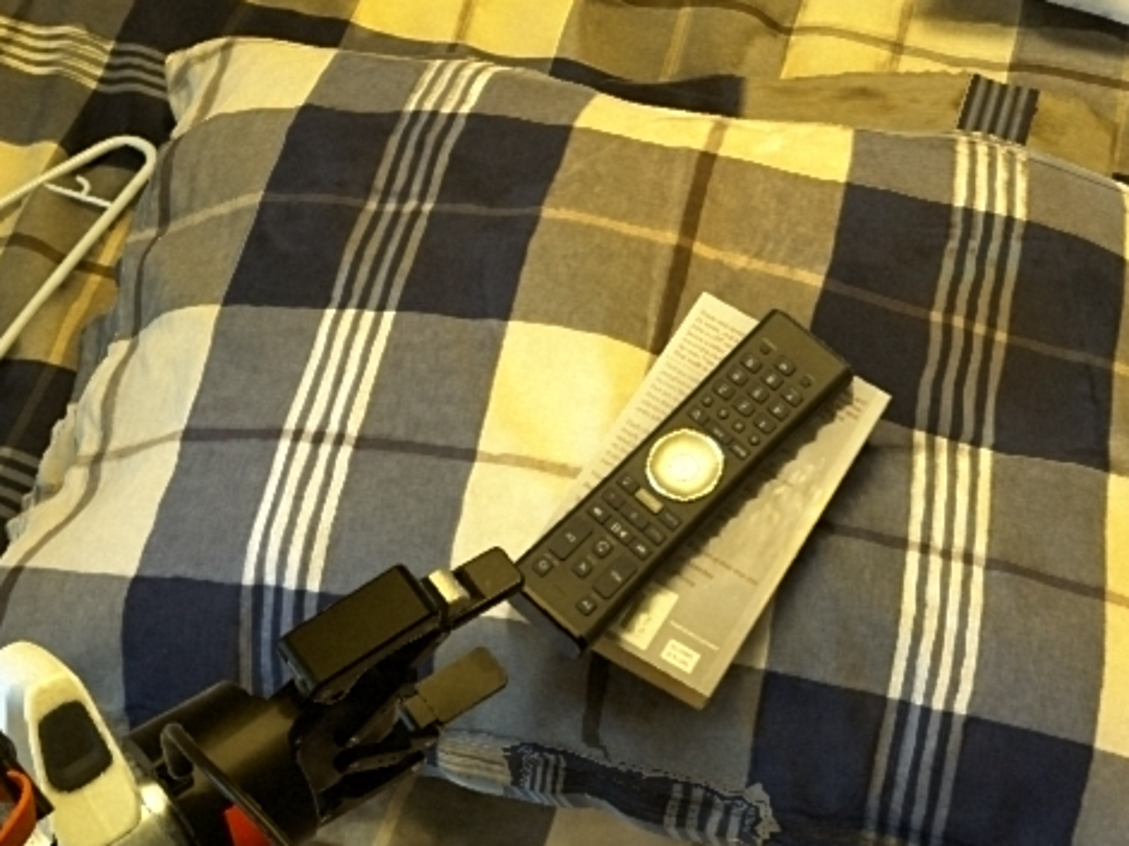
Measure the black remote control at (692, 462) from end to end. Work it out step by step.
Real size ≈ 18.9 cm
Edges: (533, 625), (815, 338)
Apparent size = √((815 − 533)² + (625 − 338)²) = 402 px
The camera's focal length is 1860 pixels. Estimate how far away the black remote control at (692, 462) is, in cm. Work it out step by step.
Depth = focal length × real size / apparent size = 1860 × 18.9 / 402 = 87.4 cm
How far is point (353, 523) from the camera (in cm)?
88.6
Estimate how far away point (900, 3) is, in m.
1.274
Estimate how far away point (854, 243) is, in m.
0.992
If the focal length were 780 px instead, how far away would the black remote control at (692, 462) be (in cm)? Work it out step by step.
Depth = focal length × real size / apparent size = 780 × 18.9 / 402 = 36.7 cm
